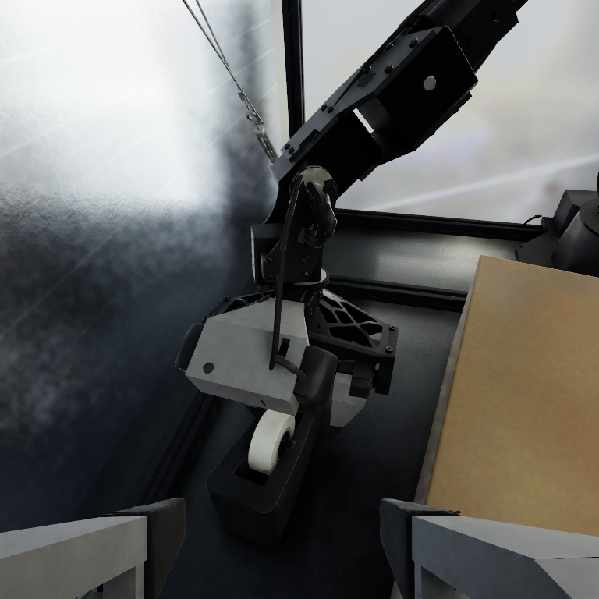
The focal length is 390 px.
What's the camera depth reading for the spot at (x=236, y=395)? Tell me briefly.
Somewhere near 0.204 meters.
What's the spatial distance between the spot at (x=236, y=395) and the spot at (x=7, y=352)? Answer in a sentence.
It comes to 0.127 meters.
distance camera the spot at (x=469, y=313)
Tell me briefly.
Approximately 0.299 meters.
